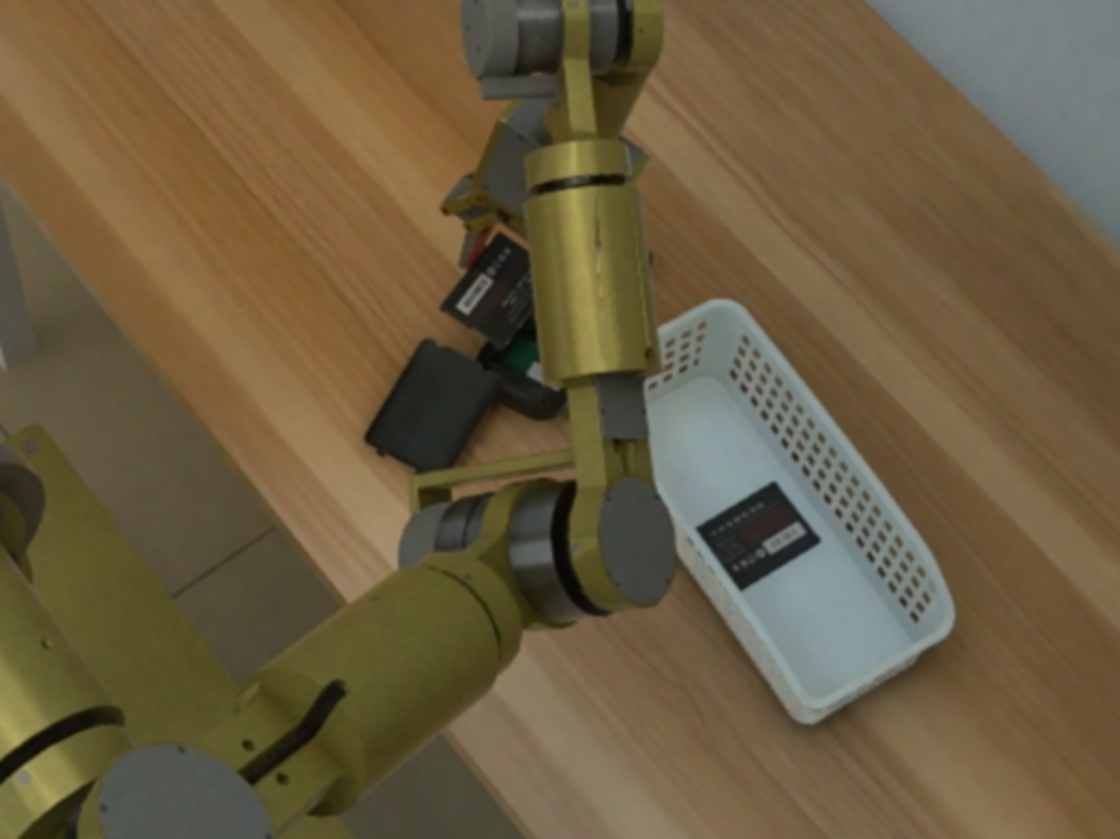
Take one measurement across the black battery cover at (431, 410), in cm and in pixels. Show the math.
Actual span: about 8.6 cm
Opposite edges: (401, 462), (465, 355)
Span in the image = sqrt((465 - 401)^2 + (462 - 355)^2) = 125 px
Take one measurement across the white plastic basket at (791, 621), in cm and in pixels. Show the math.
Actual span: about 14.2 cm
Opposite edges: (687, 564), (854, 448)
Span in the image = sqrt((854 - 687)^2 + (564 - 448)^2) = 203 px
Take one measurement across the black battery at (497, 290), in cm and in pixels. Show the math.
Actual span: about 5.2 cm
Opposite edges: (469, 269), (529, 314)
Span in the image = sqrt((529 - 469)^2 + (314 - 269)^2) = 75 px
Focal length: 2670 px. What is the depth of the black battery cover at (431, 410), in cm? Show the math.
Depth = focal length * actual span / span in the image = 2670 * 8.6 / 125 = 183.7 cm
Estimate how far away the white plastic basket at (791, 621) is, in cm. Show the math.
Depth = focal length * actual span / span in the image = 2670 * 14.2 / 203 = 186.8 cm
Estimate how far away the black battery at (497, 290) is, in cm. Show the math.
Depth = focal length * actual span / span in the image = 2670 * 5.2 / 75 = 185.1 cm
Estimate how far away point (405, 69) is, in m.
1.992
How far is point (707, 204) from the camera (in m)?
1.925
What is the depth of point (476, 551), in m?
1.459
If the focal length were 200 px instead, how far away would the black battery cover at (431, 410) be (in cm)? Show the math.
Depth = focal length * actual span / span in the image = 200 * 8.6 / 125 = 13.8 cm
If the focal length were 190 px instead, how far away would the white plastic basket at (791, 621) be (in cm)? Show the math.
Depth = focal length * actual span / span in the image = 190 * 14.2 / 203 = 13.3 cm
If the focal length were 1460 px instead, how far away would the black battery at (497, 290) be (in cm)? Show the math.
Depth = focal length * actual span / span in the image = 1460 * 5.2 / 75 = 101.2 cm
